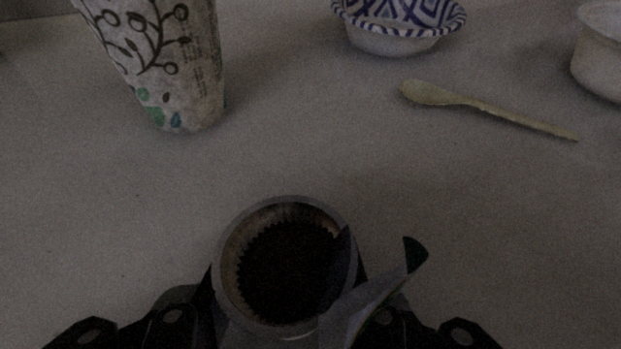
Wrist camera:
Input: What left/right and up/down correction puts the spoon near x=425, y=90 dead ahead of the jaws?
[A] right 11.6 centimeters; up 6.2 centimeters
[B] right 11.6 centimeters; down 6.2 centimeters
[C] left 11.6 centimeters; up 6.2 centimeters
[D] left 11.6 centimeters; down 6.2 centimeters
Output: [A]
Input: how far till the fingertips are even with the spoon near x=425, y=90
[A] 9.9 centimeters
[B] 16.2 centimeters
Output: [B]
